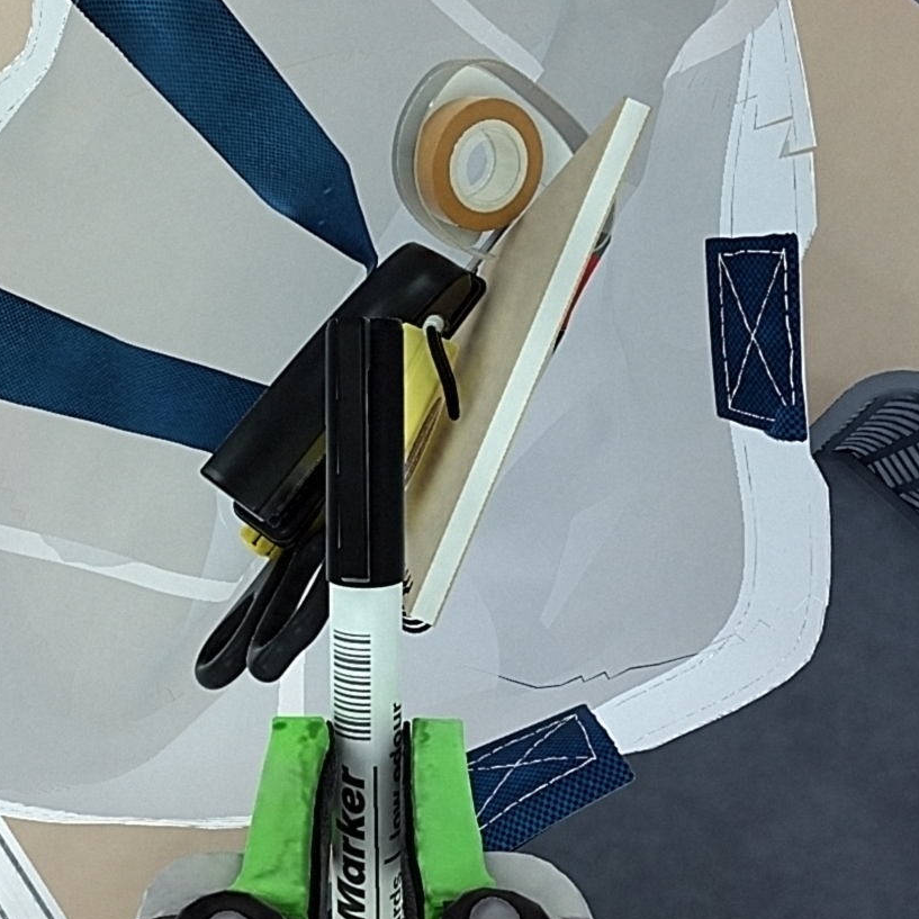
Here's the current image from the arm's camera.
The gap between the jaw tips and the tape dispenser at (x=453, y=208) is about 9.4 inches.
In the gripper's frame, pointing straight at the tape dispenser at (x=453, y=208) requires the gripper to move up.
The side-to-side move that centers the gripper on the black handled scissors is 1.3 inches left.
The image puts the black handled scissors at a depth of 10.7 inches.
